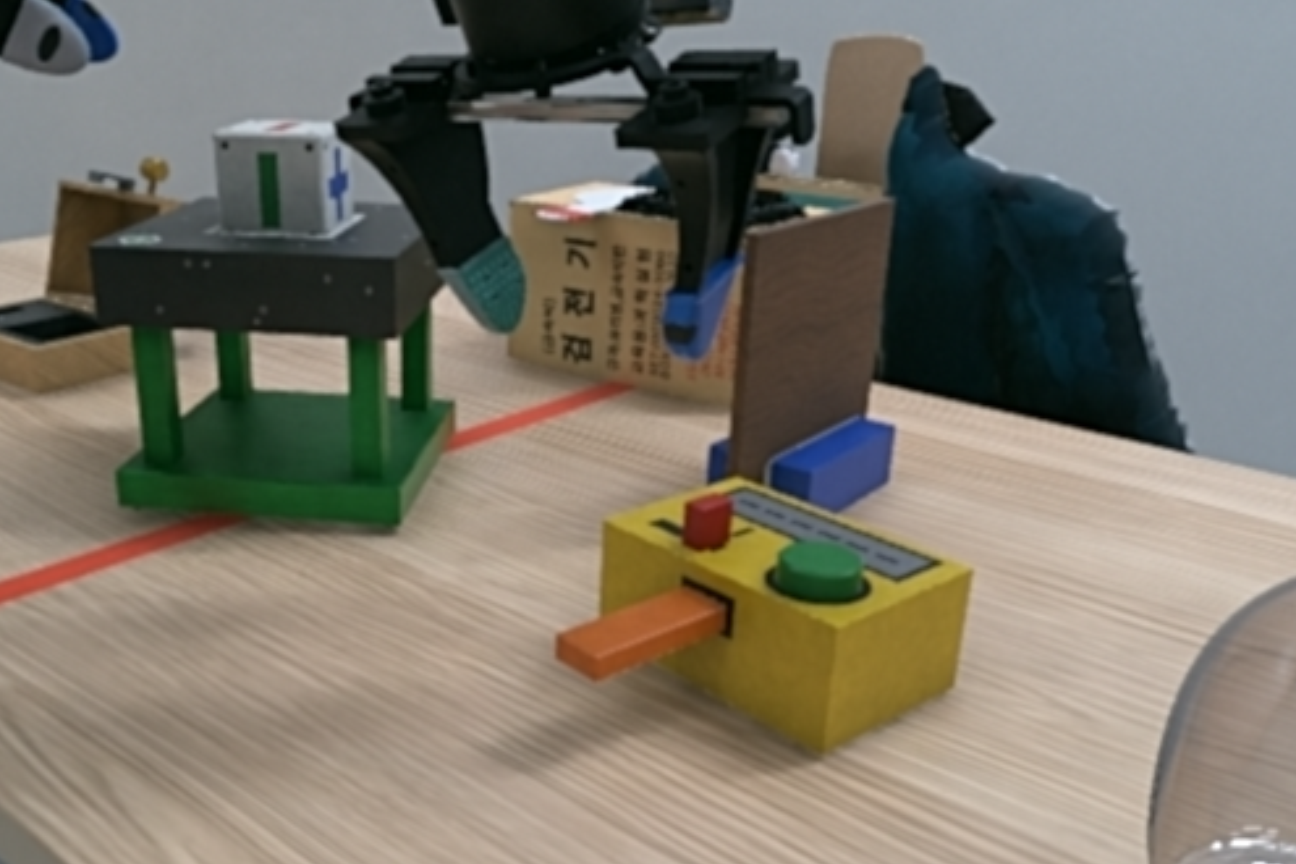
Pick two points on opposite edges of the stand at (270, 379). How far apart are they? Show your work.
True span ≈ 12.2 cm
Opposite edges: (266, 518), (275, 233)
Span in pixels = √((275 − 266)² + (518 − 233)²) = 285 px
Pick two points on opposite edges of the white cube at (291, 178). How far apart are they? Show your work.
True span ≈ 6.0 cm
Opposite edges: (217, 178), (350, 178)
Span in pixels = 350 − 217 = 133 px
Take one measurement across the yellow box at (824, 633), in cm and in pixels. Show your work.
True span ≈ 12.7 cm
Opposite edges: (602, 548), (955, 683)
Span in pixels = √((955 − 602)² + (683 − 548)²) = 378 px
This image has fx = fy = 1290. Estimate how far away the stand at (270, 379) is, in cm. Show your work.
Distance from the camera = focal length × true span ÷ span in pixels = 1290 × 12.2 ÷ 285 = 55.2 cm
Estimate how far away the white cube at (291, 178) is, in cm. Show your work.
Distance from the camera = focal length × true span ÷ span in pixels = 1290 × 6.0 ÷ 133 = 58.2 cm
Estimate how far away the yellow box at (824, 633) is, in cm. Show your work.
Distance from the camera = focal length × true span ÷ span in pixels = 1290 × 12.7 ÷ 378 = 43.3 cm
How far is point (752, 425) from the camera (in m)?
0.551
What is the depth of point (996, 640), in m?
0.477
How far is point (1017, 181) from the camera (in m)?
0.764
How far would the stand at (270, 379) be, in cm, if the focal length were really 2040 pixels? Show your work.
Distance from the camera = focal length × true span ÷ span in pixels = 2040 × 12.2 ÷ 285 = 87.3 cm
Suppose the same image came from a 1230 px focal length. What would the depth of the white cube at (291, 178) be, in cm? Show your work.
Distance from the camera = focal length × true span ÷ span in pixels = 1230 × 6.0 ÷ 133 = 55.5 cm
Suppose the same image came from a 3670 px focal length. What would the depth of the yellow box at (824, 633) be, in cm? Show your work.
Distance from the camera = focal length × true span ÷ span in pixels = 3670 × 12.7 ÷ 378 = 123.3 cm
